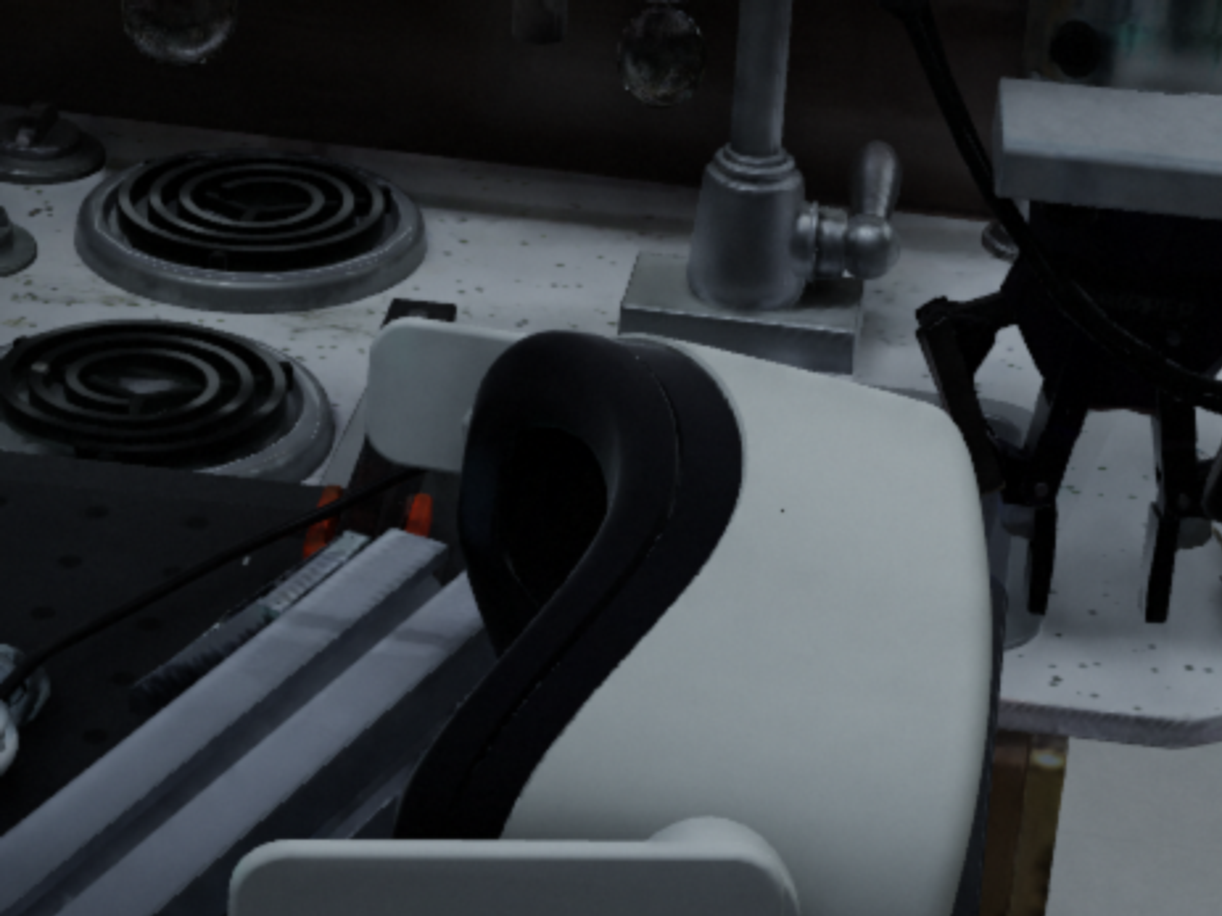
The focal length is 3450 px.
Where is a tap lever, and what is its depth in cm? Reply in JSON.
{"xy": [869, 230], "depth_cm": 131.2}
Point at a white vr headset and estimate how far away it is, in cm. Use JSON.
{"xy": [611, 785], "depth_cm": 54.7}
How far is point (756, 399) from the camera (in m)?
0.64
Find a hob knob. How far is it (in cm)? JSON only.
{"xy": [19, 141], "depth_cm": 138.9}
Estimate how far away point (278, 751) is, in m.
0.71
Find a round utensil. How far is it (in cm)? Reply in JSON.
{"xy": [645, 64], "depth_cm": 137.5}
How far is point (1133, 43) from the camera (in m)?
1.06
